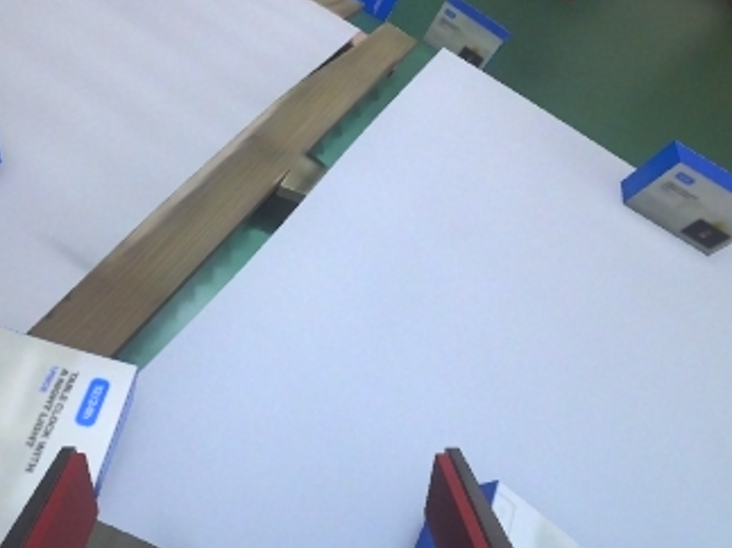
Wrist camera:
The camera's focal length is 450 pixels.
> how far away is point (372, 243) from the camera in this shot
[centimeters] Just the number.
51.0
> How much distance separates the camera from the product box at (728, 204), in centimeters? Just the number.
81.2
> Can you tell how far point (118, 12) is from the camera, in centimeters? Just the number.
52.1
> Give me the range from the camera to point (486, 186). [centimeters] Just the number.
68.8
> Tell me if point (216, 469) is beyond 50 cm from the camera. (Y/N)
N.
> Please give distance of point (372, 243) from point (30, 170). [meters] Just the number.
0.345
